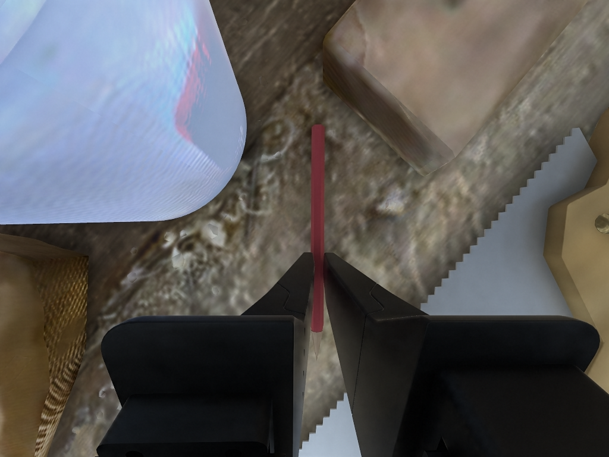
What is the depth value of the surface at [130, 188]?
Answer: Close to 7.2 centimetres.
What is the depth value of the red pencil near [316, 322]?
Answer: Close to 11.0 centimetres.
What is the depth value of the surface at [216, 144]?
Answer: Close to 9.6 centimetres.
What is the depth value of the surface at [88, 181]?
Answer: Close to 5.8 centimetres.
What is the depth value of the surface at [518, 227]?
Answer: Close to 10.9 centimetres.
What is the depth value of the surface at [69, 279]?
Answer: Close to 11.7 centimetres.
